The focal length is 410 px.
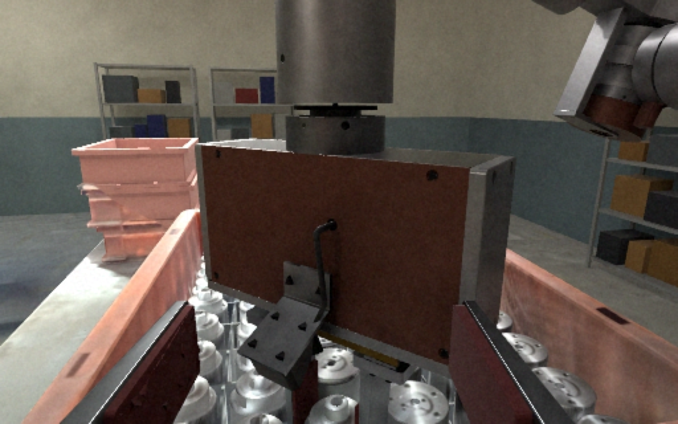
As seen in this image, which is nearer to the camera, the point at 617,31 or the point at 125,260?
the point at 617,31

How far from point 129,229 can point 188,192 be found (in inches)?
8.66

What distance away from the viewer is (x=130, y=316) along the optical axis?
263 mm

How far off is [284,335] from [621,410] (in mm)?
216

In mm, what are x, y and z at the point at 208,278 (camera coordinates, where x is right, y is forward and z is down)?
(-75, 237, 38)

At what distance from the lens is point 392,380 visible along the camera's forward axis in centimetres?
17.9

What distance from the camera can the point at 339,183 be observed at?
6.68 inches

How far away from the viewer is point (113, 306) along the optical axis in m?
0.275

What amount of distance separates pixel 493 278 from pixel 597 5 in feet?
1.700

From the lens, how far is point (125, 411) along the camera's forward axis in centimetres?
7.8

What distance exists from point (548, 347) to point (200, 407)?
251 mm

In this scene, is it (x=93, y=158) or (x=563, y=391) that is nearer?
(x=563, y=391)

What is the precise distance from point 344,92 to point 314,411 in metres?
0.177

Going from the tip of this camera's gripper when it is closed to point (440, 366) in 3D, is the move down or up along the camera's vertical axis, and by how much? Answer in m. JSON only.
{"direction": "down", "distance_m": 0.024}

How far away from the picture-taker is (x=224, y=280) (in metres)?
0.227

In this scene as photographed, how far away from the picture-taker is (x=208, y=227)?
0.739 ft

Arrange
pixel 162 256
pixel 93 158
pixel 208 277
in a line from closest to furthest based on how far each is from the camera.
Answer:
pixel 208 277
pixel 162 256
pixel 93 158

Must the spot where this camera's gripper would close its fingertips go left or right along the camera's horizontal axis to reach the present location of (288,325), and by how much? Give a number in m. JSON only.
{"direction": "left", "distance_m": 0.019}

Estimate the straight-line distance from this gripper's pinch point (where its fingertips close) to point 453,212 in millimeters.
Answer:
63

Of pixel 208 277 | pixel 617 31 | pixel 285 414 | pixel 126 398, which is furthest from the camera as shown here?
pixel 617 31

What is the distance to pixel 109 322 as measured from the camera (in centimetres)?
25.5

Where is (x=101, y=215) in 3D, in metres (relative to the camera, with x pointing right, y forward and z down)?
(-0.755, 1.312, 0.011)

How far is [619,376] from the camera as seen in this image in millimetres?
250

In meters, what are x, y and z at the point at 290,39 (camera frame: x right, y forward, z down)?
(-0.019, 0.164, -0.069)

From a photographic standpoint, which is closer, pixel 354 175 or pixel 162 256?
pixel 354 175

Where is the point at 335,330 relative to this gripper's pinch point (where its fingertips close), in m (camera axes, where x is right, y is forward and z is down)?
(0.002, 0.070, 0.018)

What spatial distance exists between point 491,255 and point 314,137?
8.5 centimetres
